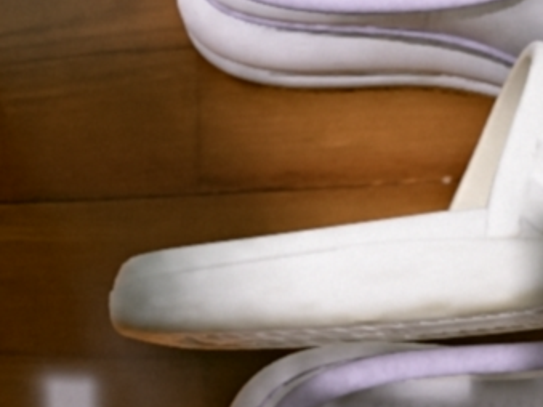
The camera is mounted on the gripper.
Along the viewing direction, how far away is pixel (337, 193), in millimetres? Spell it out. Two hundred fifty millimetres
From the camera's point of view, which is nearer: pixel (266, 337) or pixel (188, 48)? Pixel (266, 337)
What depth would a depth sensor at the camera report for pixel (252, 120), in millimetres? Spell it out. Two hundred fifty-eight millimetres
